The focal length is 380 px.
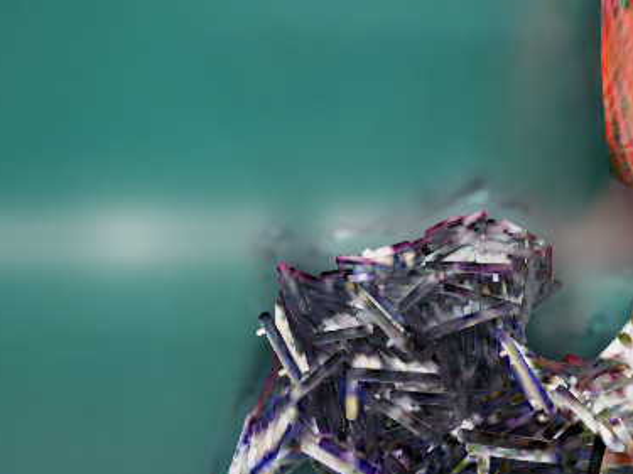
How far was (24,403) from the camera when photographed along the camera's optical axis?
0.384 feet

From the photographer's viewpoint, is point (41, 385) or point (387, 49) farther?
point (41, 385)

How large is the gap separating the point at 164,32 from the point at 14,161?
5.0 cm

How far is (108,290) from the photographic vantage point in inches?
4.44

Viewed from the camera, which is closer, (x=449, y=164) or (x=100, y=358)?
(x=449, y=164)

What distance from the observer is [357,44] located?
3.83 inches

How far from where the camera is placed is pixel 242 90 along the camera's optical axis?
0.347 feet

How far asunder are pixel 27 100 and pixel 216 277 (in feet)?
0.231

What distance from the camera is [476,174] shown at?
3.42 inches

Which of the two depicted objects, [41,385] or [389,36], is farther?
[41,385]

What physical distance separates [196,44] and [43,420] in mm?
99

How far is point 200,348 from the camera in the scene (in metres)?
0.105

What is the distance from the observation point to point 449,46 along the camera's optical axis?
90 millimetres

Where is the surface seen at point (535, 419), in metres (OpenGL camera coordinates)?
(0.049, -0.040, -0.077)

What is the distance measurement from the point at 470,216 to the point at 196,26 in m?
0.089

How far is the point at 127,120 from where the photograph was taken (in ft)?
0.375

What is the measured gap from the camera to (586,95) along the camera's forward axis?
0.079 meters

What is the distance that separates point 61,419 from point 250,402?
0.045 meters

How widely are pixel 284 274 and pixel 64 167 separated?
6.5cm

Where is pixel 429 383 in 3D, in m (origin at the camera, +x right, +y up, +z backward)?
(0.026, -0.031, -0.080)

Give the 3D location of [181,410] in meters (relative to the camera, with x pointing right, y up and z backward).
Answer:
(-0.027, -0.040, -0.106)
